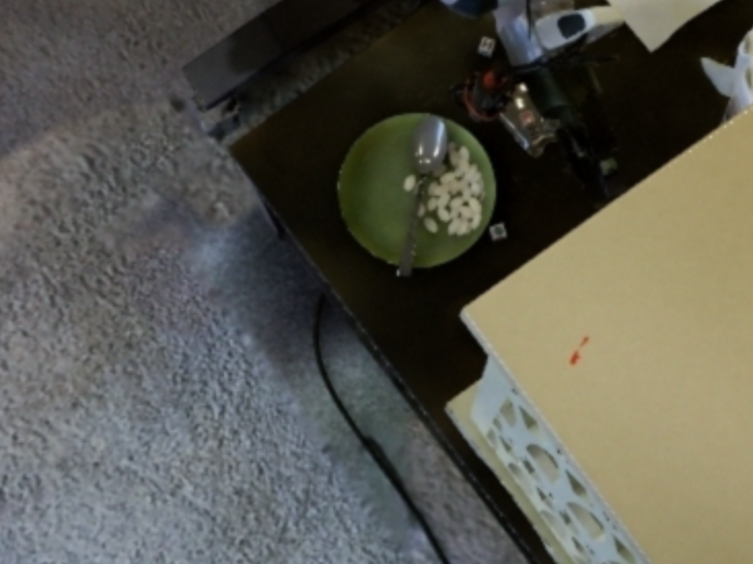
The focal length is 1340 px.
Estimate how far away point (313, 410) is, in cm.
195.3
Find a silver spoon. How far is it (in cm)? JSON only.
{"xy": [433, 138], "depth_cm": 159.6}
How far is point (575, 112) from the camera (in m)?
1.41
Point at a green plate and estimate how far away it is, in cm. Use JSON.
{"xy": [375, 159], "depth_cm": 160.3}
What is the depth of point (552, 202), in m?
1.60
